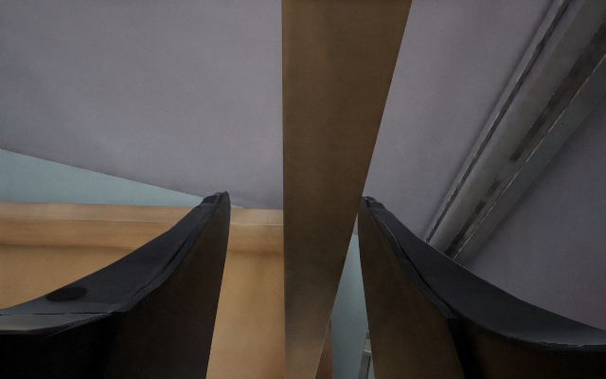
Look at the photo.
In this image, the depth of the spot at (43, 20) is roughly 0.276 metres.
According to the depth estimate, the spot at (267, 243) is 0.357 metres from the camera.
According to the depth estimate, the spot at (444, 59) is 0.222 metres from the camera.
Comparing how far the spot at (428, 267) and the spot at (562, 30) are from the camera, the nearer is the spot at (428, 267).
